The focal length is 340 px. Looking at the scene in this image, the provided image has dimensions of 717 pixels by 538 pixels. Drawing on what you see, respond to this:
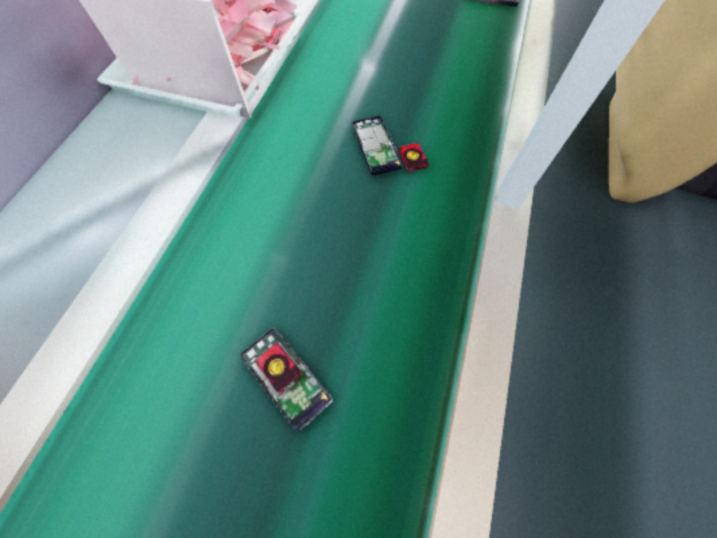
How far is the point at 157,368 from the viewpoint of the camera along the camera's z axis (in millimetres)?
394

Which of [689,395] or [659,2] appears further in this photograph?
[689,395]

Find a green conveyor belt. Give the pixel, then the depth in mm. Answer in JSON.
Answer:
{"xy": [109, 487], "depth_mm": 343}

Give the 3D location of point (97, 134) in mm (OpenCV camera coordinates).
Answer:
(-416, -214, 547)

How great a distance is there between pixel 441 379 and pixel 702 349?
0.985 ft

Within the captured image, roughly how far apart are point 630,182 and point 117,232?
0.686 metres

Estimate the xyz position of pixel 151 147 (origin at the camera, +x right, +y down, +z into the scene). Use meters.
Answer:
(-0.322, -0.188, 0.532)

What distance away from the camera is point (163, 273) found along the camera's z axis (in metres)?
0.448

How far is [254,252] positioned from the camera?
0.459 m

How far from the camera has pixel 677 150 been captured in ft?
1.266

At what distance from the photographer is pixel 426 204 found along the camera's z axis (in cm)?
48.9

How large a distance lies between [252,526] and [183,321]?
0.776 ft

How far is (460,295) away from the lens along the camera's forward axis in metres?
0.427

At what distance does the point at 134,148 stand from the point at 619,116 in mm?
686

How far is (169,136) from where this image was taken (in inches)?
21.33

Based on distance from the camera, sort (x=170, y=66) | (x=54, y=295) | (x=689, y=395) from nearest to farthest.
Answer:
(x=689, y=395), (x=54, y=295), (x=170, y=66)

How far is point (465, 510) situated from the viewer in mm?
320

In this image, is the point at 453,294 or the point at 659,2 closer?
the point at 659,2
